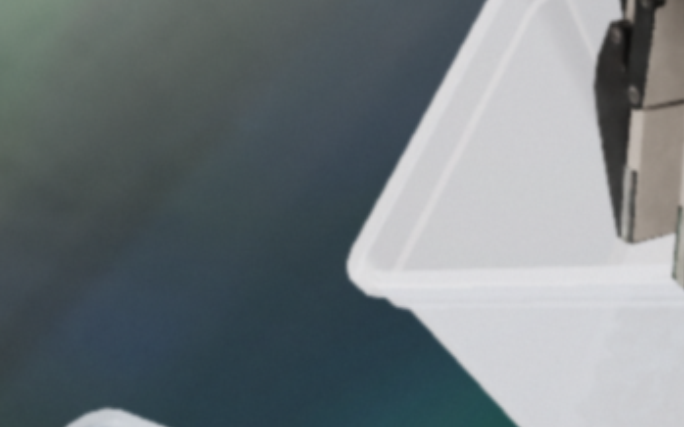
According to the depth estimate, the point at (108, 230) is 88 cm from the camera.
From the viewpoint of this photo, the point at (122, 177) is 91 cm away.
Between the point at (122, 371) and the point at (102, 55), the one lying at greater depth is the point at (102, 55).
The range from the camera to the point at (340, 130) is 84 cm.
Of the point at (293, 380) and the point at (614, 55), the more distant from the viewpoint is the point at (293, 380).
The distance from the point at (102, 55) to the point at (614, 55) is 68 cm.
